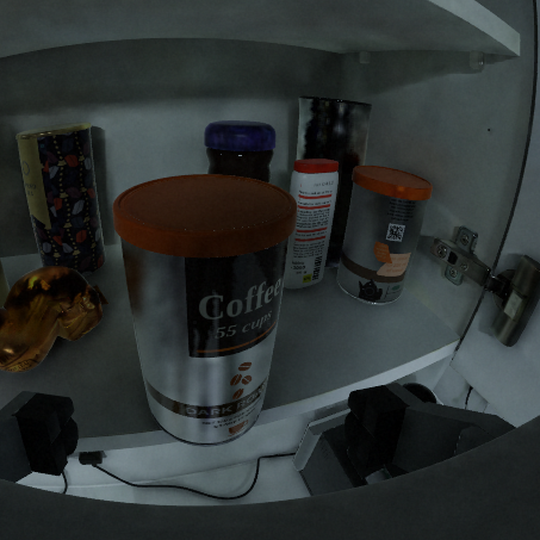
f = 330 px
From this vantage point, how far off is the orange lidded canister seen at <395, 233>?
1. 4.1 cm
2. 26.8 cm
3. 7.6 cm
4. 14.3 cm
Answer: 2.
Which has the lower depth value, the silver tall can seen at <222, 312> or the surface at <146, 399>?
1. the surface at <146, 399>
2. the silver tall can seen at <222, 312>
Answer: 2.
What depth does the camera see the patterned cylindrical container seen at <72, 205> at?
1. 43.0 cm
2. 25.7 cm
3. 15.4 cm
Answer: 2.
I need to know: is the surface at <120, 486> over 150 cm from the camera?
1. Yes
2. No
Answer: 2.
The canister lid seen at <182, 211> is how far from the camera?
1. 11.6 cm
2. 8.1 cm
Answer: 1.
